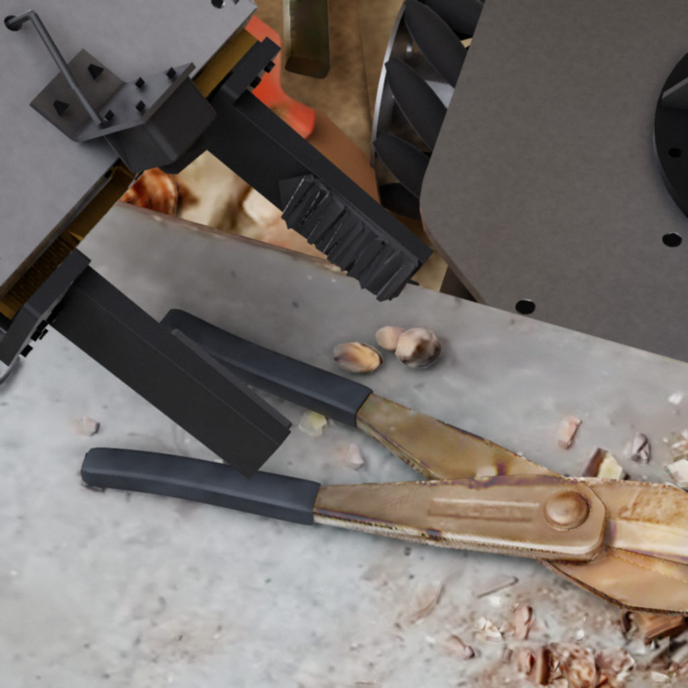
**Question:** Which is more close to camera, the surface at (210, 109) or the surface at (480, 160)?
A) the surface at (480, 160)
B) the surface at (210, 109)
**Answer:** B)

**Question:** Looking from the camera, how much further away is the surface at (517, 95) than the pliers at (617, 544)?
A) 50cm
B) 92cm
C) 169cm
D) 310cm
**Answer:** B)

**Question:** Check whether the distance from the camera to the surface at (115, 369) exceeds 62cm.
A) No
B) Yes
**Answer:** B)

**Question:** depth of the surface at (165, 29)
A) 150cm
B) 81cm
C) 513cm
D) 277cm
**Answer:** B)

